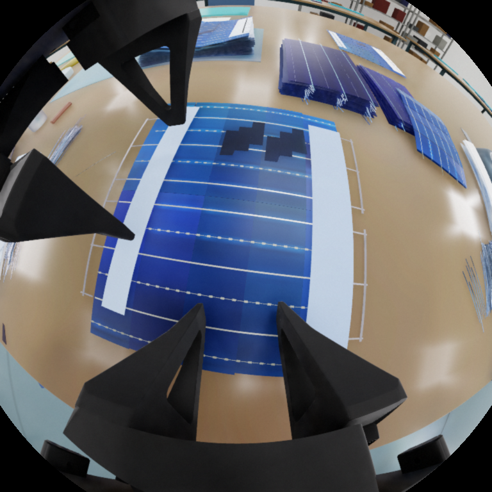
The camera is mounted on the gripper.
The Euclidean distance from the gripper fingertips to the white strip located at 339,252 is 0.073 m.
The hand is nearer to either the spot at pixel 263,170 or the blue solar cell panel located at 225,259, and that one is the blue solar cell panel located at 225,259.
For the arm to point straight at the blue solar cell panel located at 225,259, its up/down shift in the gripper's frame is 0.019 m up.
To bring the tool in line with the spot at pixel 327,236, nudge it right.
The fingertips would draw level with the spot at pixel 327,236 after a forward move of 0.033 m.
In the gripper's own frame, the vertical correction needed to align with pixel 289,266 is 0.016 m up.
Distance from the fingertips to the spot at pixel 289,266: 0.039 m.
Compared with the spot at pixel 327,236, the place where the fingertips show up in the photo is lower.
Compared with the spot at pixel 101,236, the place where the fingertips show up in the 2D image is lower.
